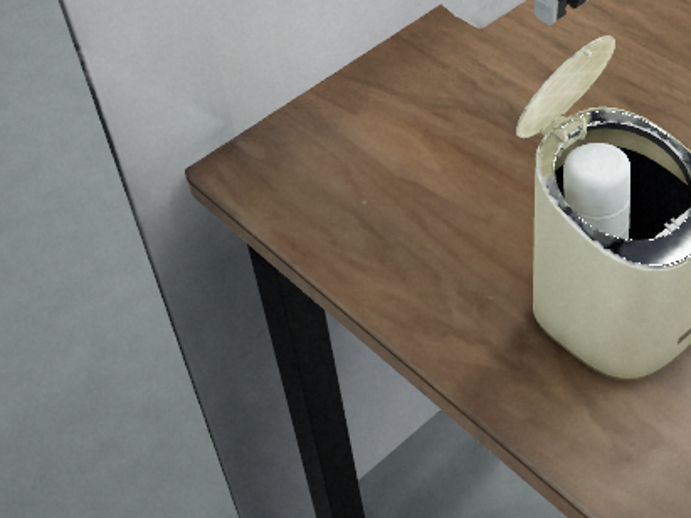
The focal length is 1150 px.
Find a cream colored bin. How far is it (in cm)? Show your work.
Pixel: (611, 327)
Opposite edges: (608, 35), (640, 378)
Span in the image = √((640 - 608)² + (378 - 35)²) = 344 px
Real span ≈ 26.8 cm
Distance from the camera = focal length × real span / span in the image = 1150 × 26.8 / 344 = 89.6 cm
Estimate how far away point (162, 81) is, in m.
1.060
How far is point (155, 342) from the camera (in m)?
1.931
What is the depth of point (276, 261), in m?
1.050
